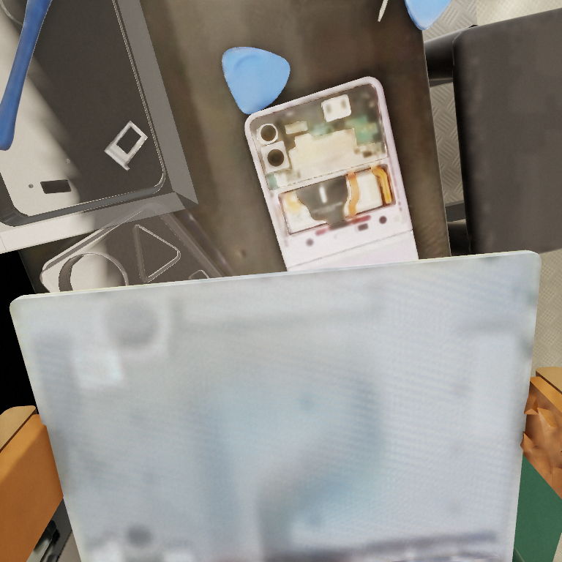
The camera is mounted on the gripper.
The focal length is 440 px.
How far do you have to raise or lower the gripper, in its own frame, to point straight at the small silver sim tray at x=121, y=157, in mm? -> up 36 millimetres
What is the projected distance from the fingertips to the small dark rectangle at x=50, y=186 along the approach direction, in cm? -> 18.7 centimetres
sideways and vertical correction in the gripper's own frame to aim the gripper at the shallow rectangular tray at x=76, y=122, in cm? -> left 9.9 centimetres and up 5.4 centimetres
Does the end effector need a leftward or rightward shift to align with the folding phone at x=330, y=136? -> right
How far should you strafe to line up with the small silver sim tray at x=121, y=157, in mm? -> left 77 millimetres
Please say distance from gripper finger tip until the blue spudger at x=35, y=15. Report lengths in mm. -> 237 millimetres
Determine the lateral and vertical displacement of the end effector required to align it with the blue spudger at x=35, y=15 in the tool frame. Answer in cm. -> left 11.0 centimetres and up 10.2 centimetres
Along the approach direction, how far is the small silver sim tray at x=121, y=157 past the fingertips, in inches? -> 7.3 inches
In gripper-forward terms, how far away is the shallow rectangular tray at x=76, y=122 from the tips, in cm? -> 18.9 centimetres
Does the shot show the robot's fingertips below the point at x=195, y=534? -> no
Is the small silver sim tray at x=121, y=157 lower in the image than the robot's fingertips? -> no
